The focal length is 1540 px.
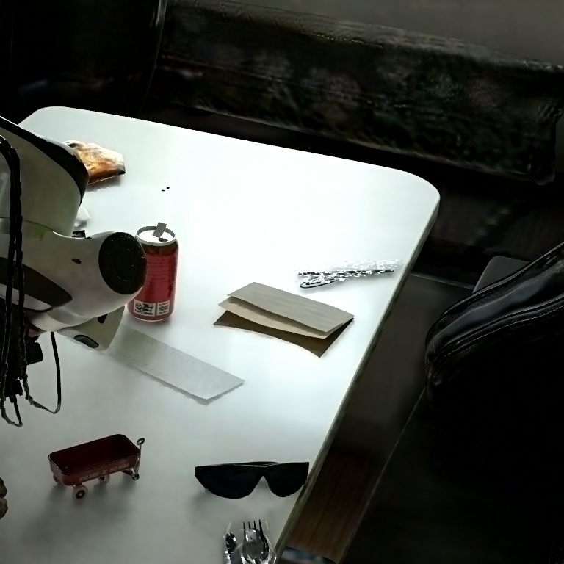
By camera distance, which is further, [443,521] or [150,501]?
[443,521]

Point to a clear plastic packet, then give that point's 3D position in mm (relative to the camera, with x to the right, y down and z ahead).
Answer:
[325, 271], at (66, -16, 2324)

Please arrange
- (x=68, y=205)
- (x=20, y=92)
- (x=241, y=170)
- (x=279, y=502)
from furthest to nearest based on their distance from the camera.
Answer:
1. (x=20, y=92)
2. (x=241, y=170)
3. (x=279, y=502)
4. (x=68, y=205)

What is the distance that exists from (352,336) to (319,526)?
0.936m

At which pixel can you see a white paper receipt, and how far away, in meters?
(140,348), 2.070 meters

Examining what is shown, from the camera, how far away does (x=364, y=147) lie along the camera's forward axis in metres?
3.409

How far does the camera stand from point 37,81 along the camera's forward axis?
311.2cm

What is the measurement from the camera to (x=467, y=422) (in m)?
2.228

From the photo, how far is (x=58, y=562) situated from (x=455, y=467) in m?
0.810

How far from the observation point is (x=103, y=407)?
1930 mm

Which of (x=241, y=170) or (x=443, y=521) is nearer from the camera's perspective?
(x=443, y=521)

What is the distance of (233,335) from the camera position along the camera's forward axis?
2.134m

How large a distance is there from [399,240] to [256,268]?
0.894 ft

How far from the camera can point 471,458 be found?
7.580 feet

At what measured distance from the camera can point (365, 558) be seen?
81.10 inches

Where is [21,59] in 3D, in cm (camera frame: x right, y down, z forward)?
(-52.4, -44.7, 310.5)

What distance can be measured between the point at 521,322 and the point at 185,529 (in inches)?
27.09

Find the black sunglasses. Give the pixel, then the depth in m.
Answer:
[216,476], 1.775 m

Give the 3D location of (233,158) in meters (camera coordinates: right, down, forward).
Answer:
(-0.084, -0.217, 2.710)

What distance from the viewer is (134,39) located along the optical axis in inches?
123.99
